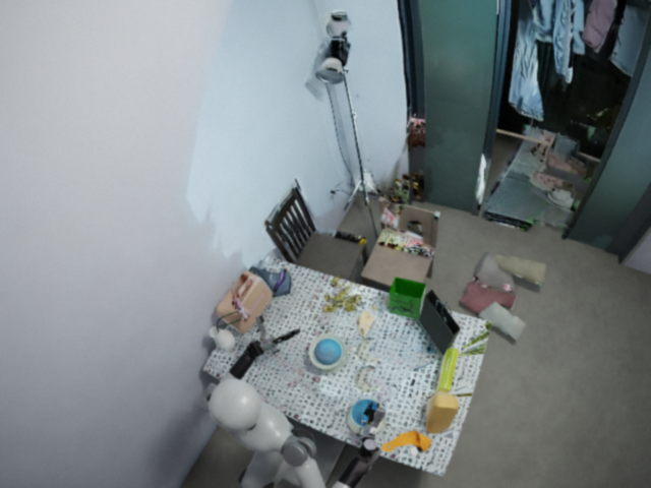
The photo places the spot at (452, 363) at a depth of 4.7 ft.
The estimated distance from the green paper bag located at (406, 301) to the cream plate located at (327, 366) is 1.8 ft.
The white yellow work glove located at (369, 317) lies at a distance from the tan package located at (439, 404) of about 2.3 ft.
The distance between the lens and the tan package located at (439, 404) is 4.2 ft.
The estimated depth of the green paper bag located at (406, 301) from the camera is 5.5 ft.
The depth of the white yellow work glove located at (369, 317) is 6.1 ft.
